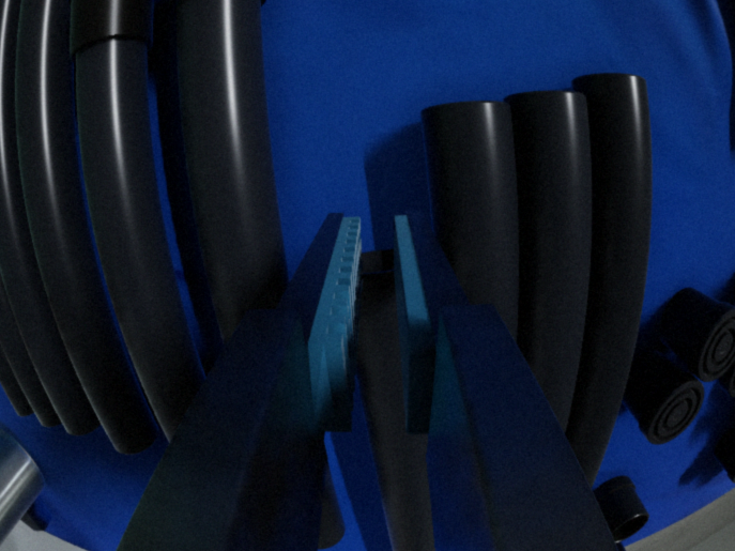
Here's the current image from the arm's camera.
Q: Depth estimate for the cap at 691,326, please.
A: 0.101 m.
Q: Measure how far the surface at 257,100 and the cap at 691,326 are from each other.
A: 0.169 m.
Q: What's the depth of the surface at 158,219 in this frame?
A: 0.101 m.
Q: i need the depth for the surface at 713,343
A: 0.091 m.
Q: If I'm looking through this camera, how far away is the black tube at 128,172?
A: 0.088 m.
